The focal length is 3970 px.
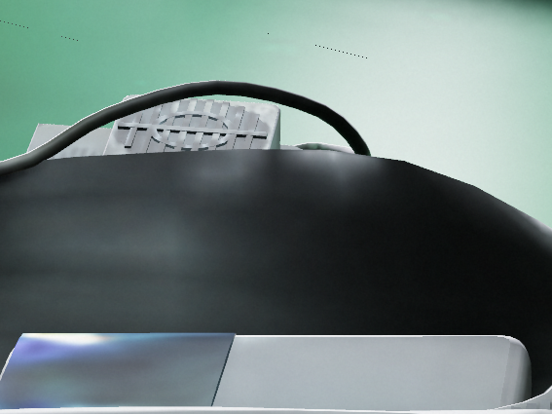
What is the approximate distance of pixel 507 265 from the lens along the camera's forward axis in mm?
914

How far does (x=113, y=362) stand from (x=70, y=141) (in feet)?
0.23

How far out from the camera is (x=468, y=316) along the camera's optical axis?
92.4cm

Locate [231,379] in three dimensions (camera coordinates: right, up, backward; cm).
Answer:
(-1.0, -3.9, -89.7)

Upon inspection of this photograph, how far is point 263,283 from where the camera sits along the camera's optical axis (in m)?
0.94

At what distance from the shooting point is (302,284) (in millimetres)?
943

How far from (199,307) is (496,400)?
0.10 metres

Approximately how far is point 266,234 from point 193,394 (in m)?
0.07

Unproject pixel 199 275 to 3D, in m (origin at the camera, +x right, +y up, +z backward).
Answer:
(-0.018, -0.016, -0.949)

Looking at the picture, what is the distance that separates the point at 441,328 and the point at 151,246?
7.5 centimetres

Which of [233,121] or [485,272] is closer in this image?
[485,272]

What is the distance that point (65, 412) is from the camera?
2.790 feet

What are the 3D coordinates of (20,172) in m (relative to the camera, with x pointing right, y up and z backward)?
(-0.061, 0.008, -0.951)

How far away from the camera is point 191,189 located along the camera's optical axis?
948 mm

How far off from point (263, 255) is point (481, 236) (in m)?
0.06

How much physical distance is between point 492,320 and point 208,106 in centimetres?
12.2

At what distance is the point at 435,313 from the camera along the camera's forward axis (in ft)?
3.05

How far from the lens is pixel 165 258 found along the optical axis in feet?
3.12

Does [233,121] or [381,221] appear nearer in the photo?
[381,221]

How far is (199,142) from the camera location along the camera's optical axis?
3.242 ft
